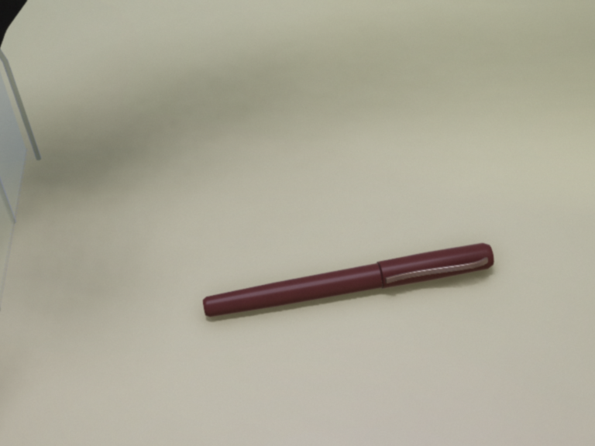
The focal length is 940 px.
The dark red fountain pen at (x=457, y=265): more than 100 centimeters from the lens or not? Write 1 for yes and 0 for no. Answer: 0
How far off is the spot at (x=448, y=269) from whoever took this picture? Answer in centimetres. Just the number. Answer: 44.2
What's the as-the-crow-flies distance from the dark red fountain pen at (x=457, y=265) to the spot at (x=212, y=315)? Answer in centimetres. Just the number. Answer: 11.7
How far does the spot at (x=452, y=251) lie from the point of view of this shot? Answer in centimetres. Just the number. Answer: 44.8
